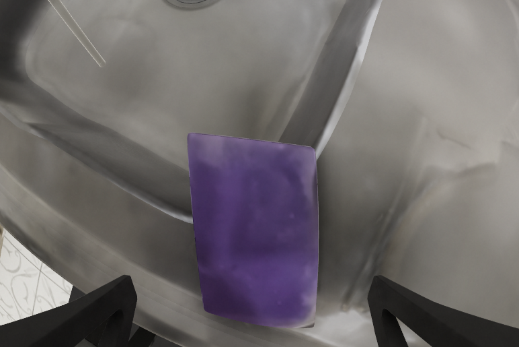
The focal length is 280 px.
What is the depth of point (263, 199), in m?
0.154
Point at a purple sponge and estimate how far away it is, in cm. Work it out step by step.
Pixel: (255, 244)
Endpoints: (193, 230), (318, 230)
Size in the image = 318 - 193 = 125 px
Real size ~ 7.2 cm
Depth = focal length * real size / size in the image = 280 * 7.2 / 125 = 16.1 cm
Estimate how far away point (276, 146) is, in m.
0.157
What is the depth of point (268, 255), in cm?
15.2
